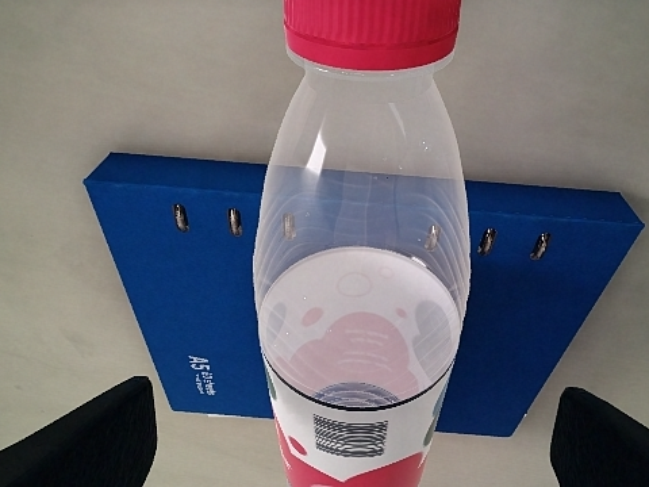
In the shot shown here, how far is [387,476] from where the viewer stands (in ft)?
0.504

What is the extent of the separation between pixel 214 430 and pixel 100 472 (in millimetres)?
214

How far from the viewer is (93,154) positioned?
17.8cm

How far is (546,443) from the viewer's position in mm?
275

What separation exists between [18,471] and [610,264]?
0.579ft

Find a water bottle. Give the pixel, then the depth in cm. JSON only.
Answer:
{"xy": [346, 384], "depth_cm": 11.5}

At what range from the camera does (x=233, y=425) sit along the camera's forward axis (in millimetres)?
290

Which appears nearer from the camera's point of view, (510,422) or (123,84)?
(123,84)

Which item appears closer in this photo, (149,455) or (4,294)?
(149,455)

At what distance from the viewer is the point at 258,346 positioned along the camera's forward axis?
214 millimetres

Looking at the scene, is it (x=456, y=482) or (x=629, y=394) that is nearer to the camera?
(x=629, y=394)

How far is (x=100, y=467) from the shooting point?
0.313ft

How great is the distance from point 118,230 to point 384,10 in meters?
0.135

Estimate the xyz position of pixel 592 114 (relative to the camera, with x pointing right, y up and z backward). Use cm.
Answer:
(9.0, 4.3, -15.0)

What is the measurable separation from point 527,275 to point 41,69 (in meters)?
0.184

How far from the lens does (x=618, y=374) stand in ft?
0.756

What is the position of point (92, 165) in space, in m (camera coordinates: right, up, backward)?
(-0.088, 0.030, -0.181)

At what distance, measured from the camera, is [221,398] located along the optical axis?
24.8cm
